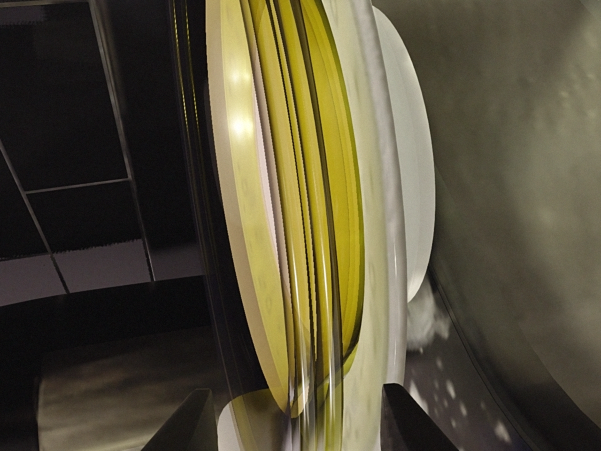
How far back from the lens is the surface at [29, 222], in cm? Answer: 63.5cm
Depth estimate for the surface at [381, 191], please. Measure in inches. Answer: 4.6in
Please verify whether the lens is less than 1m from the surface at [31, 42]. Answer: Yep
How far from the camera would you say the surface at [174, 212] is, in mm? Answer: 660mm
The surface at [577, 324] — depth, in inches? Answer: 6.8in
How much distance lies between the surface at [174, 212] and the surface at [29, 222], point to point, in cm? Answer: 15.0cm
